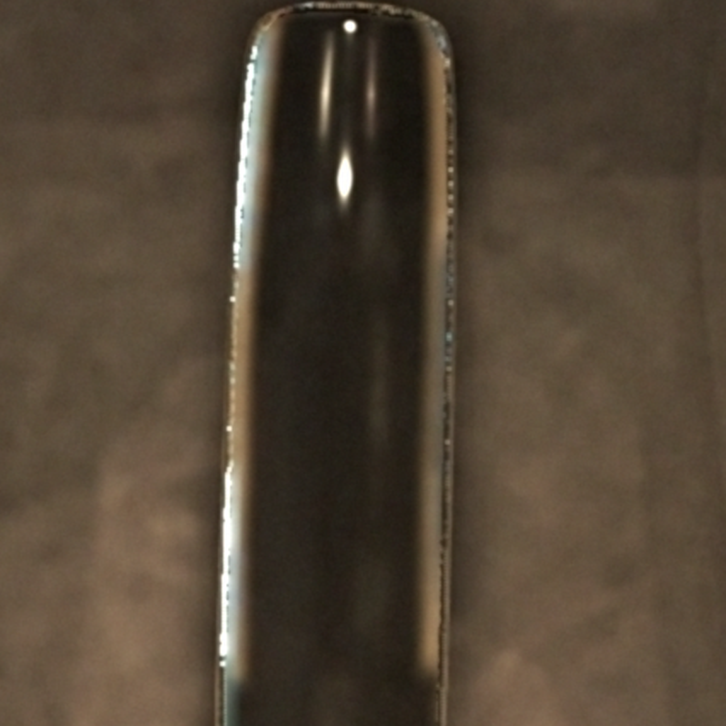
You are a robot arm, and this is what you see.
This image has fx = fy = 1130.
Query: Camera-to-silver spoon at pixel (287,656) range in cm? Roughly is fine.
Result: 8 centimeters.
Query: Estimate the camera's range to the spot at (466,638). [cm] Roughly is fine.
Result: 8 centimeters.
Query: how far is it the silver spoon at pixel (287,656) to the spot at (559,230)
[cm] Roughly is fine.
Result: 4 centimeters.
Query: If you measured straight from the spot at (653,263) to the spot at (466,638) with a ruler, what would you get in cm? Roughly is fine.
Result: 3 centimeters.
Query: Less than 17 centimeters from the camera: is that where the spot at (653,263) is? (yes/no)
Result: Yes.
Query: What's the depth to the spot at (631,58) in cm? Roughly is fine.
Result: 8 centimeters.
